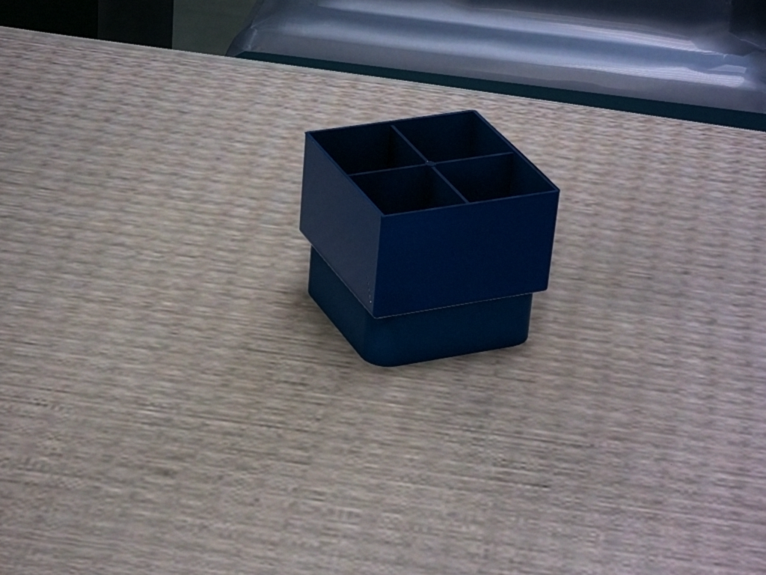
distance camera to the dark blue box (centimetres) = 87
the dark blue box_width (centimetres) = 9
